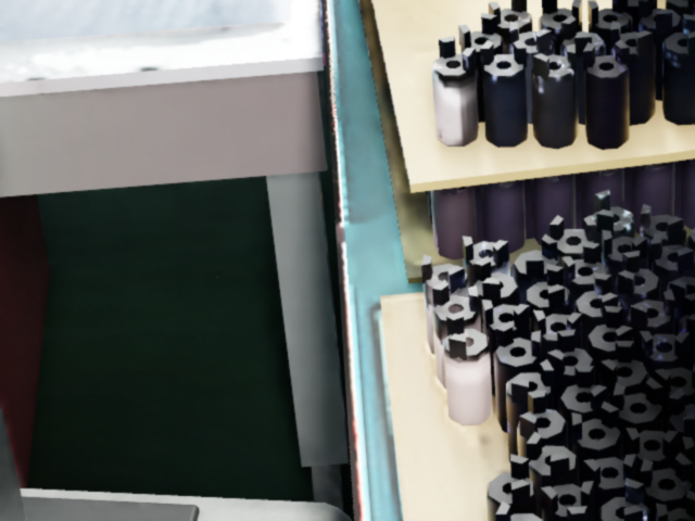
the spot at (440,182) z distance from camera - 1.33 m.
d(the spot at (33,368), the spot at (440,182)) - 1.20 m.
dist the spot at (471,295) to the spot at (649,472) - 0.16 m.
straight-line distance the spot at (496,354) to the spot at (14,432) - 1.15 m.
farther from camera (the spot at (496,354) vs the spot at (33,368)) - The spot at (33,368).
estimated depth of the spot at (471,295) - 1.25 m.
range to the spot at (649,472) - 1.14 m.
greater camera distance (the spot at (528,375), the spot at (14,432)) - The spot at (14,432).
